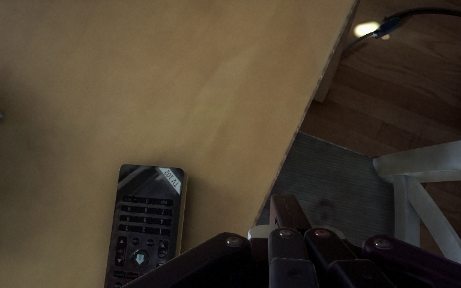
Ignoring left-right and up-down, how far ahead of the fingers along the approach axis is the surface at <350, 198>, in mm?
345 mm
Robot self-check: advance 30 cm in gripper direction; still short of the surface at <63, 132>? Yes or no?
no
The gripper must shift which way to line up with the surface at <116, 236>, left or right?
left
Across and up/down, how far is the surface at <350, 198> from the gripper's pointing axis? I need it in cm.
16.1 cm to the right and 13.6 cm down
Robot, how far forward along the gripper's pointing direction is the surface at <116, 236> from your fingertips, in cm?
10.3 cm
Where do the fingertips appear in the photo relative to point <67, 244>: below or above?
above
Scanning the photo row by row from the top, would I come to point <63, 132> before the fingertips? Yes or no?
yes
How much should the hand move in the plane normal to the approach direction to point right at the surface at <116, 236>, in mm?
112 mm to the left and 66 mm down
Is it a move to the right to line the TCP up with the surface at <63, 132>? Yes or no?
no
